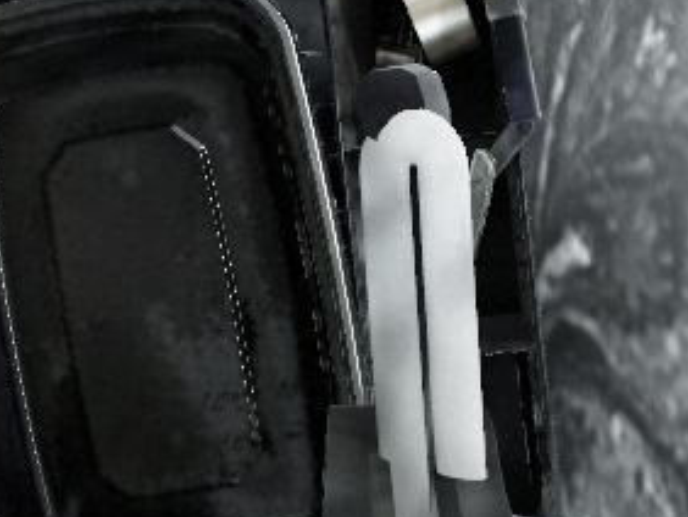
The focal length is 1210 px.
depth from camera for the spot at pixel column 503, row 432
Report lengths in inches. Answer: It's 21.4 inches away.
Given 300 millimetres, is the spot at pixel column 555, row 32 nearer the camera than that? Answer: nope
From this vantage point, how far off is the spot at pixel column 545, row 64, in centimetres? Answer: Around 55.2 centimetres.
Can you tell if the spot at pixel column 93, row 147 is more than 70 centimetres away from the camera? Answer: nope
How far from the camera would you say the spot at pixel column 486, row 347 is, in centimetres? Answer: Close to 40.3 centimetres.
